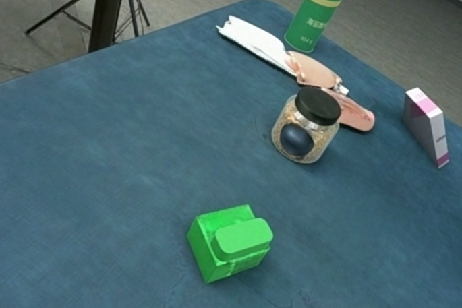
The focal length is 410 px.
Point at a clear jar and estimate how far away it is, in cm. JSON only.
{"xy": [309, 145], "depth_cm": 55.4}
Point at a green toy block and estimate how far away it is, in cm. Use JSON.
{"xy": [230, 248], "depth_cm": 37.4}
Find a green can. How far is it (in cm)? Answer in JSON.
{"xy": [311, 15], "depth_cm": 79.1}
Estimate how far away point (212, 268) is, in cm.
38.2
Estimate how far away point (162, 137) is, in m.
0.509
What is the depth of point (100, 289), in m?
0.352
